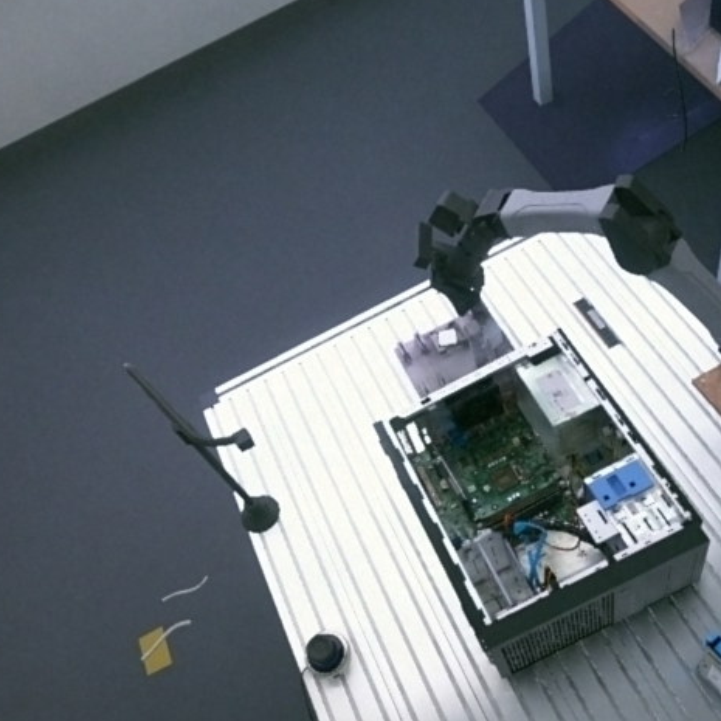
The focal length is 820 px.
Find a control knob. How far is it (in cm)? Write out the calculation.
Location: (331, 652)
Opposite edges: (327, 631), (327, 680)
Apparent size = 680 − 631 = 49 px
True size ≈ 7.7 cm
Depth = focal length × true size ÷ apparent size = 820 × 7.7 ÷ 49 = 128.9 cm
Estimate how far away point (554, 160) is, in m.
2.864
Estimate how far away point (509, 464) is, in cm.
144.8
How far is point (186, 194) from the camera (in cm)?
321.3
